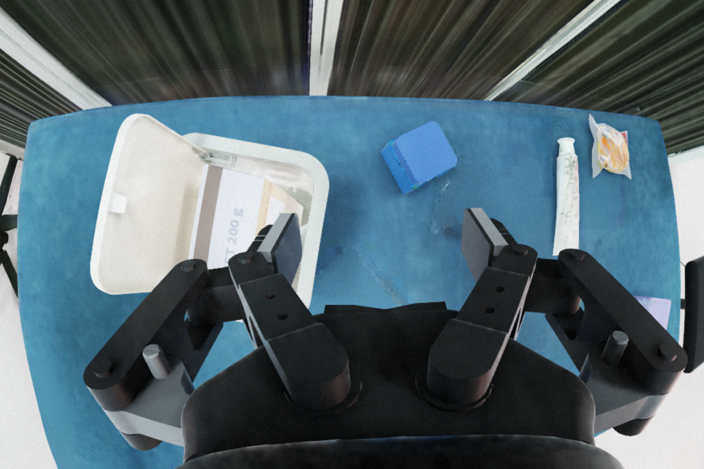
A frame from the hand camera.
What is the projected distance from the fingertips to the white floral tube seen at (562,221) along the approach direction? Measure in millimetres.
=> 304 millimetres
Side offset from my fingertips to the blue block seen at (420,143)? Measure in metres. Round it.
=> right by 0.05 metres
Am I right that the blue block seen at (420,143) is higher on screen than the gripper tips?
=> yes
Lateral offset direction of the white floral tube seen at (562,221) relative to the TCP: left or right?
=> right
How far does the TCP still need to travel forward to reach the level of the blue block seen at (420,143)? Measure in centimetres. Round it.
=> 26 centimetres
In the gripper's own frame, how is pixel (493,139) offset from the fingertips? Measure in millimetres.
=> right by 171 millimetres, down by 27 millimetres, forward by 354 millimetres
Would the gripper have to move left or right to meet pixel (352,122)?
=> left
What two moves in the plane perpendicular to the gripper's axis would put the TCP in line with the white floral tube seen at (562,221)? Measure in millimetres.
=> right by 281 millimetres, down by 139 millimetres
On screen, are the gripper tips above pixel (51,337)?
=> yes
